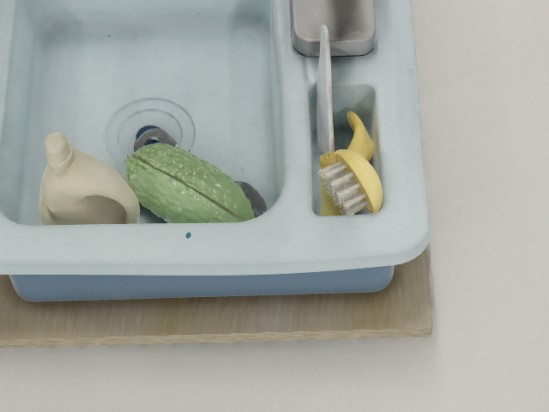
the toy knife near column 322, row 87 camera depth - 0.814 m
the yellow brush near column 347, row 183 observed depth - 0.778 m
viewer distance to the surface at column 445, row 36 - 0.972 m
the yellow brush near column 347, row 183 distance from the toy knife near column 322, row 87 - 0.069 m
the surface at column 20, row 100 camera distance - 0.869 m
